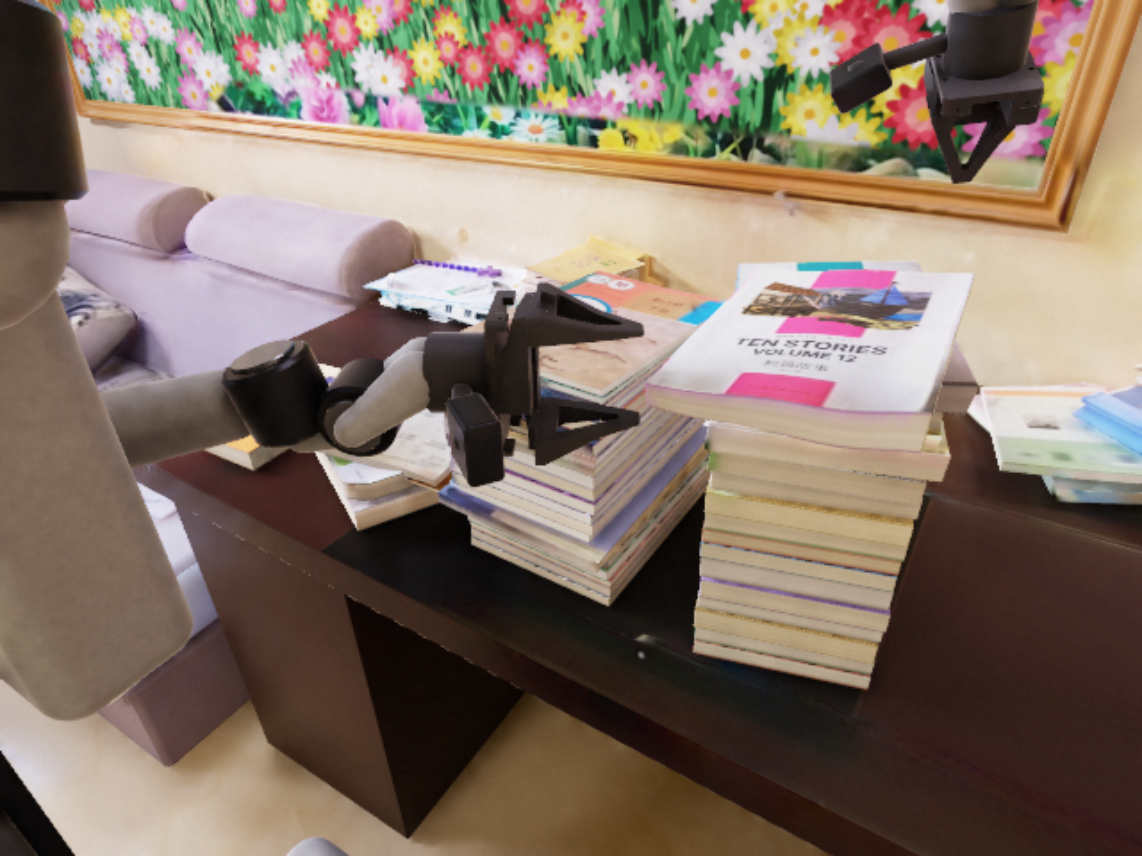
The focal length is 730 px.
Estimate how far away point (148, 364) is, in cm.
204.4
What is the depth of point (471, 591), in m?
0.773
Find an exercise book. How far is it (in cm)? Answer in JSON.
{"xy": [579, 263], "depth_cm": 129.6}
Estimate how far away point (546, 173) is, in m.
1.386
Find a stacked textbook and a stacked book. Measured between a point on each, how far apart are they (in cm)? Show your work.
Stacked textbook: at (582, 478), depth ~ 67.6 cm
Stacked book: at (818, 673), depth ~ 66.0 cm
Difference in the image plane ~ 27.5 cm
Depth difference = 67.6 - 66.0 = 1.6 cm
Straight-line distance = sqrt(difference in the image plane**2 + depth difference**2) = sqrt(27.5**2 + 1.6**2) = 27.5 cm
